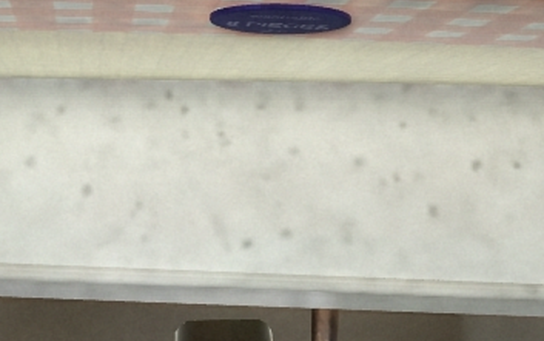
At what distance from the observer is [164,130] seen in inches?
9.28

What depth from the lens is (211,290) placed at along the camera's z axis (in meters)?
0.236

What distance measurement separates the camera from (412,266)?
236 millimetres

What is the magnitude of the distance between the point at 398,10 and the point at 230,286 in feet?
0.293

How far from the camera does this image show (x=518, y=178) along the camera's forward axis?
0.243 m

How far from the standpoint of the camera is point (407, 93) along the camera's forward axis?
24.4 cm

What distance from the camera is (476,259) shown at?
0.238m

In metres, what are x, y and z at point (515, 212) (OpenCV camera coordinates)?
(0.048, 0.008, 0.241)

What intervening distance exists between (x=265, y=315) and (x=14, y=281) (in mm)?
225

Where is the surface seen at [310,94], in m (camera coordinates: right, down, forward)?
(0.008, -0.015, 0.241)

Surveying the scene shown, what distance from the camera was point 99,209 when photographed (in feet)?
0.756

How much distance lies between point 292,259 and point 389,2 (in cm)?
9.0

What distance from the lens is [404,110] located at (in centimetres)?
24.3

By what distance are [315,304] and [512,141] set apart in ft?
0.173

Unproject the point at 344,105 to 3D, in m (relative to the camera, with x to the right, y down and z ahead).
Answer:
(0.014, -0.013, 0.242)

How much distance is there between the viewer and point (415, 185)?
24.0 cm
